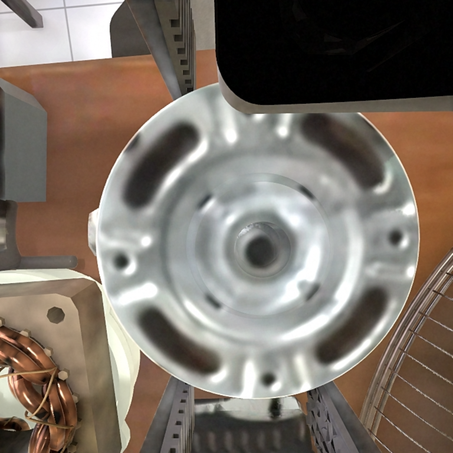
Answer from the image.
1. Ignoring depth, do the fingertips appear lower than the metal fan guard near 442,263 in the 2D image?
yes
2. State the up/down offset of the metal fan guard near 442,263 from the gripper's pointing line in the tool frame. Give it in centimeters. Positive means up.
4
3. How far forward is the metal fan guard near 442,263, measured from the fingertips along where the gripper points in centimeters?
5
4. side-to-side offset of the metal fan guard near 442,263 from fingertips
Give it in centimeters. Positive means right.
12
